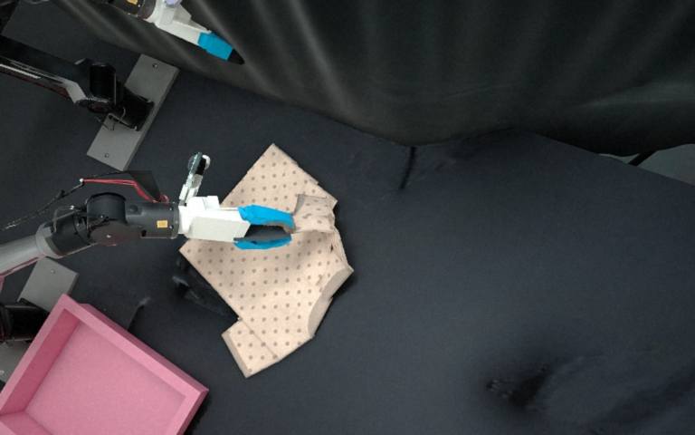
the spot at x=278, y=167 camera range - 1.082 meters.
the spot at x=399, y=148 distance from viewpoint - 1.051 meters.
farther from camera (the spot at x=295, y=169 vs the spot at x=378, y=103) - The spot at x=295, y=169.
